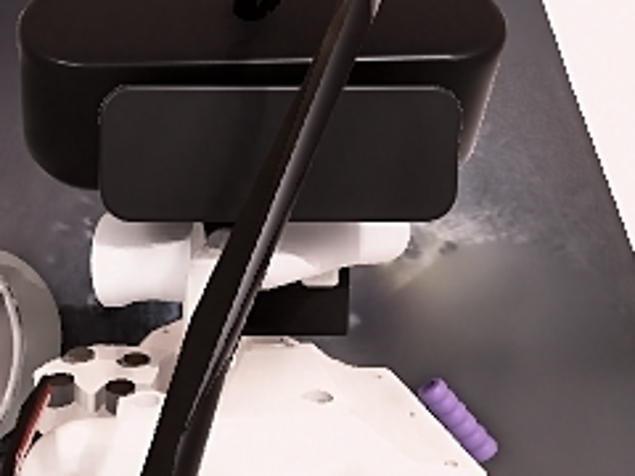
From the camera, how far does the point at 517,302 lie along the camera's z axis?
1.103 feet

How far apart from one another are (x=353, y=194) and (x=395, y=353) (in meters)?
0.243

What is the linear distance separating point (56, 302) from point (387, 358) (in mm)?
166

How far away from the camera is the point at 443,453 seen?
9.4cm

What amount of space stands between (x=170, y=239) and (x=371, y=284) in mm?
240

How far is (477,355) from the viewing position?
32.6cm

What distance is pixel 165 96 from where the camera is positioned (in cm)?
6.9

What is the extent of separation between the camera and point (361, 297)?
1.025 feet

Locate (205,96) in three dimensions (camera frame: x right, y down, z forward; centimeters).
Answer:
(-1.5, -1.8, 7.1)

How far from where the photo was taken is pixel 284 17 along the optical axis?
9.3 centimetres

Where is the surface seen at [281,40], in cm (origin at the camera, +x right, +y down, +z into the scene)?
(-0.6, -3.2, 8.9)

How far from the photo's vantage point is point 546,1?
372mm

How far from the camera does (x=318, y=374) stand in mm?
96

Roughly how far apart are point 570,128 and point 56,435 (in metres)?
0.345

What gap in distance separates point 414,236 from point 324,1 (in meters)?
0.236

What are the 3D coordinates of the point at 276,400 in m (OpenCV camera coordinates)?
(-0.007, 0.023, 0.086)

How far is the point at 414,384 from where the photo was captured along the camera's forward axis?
1.030ft
